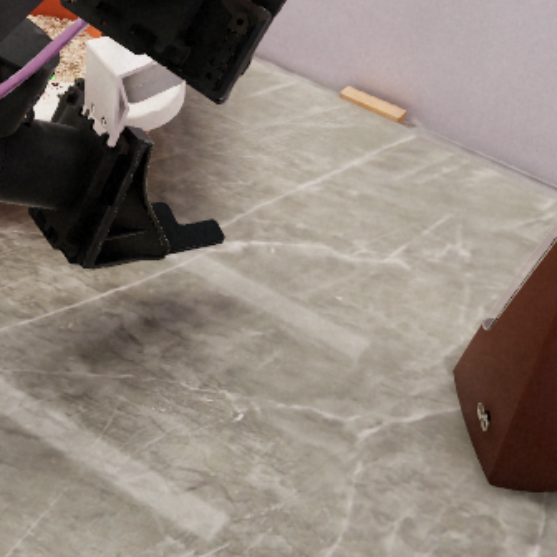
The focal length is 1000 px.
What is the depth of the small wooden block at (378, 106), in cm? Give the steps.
Physical span: about 7.6 cm
Opposite edges: (341, 91), (404, 117)
Span in pixels = sqrt((404 - 341)^2 + (117 - 91)^2) = 68 px
Depth = focal length * physical span / span in pixels = 1000 * 7.6 / 68 = 111.8 cm
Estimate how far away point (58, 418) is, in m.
0.678
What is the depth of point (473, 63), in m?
1.038
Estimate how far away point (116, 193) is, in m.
0.657
